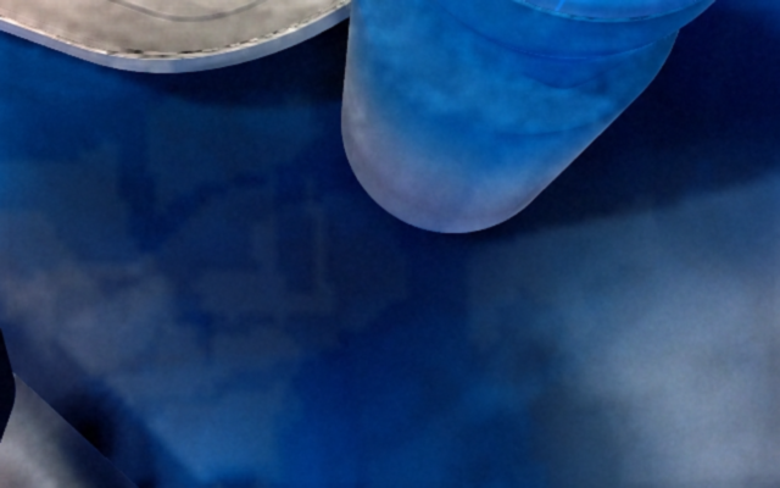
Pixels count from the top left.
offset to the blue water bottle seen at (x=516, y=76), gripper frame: right by 2.0 centimetres, up by 0.3 centimetres, forward by 9.1 centimetres
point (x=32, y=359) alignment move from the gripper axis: left by 12.2 centimetres, down by 10.9 centimetres
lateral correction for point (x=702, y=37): right
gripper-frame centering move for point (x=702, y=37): right by 11.6 centimetres, down by 2.7 centimetres
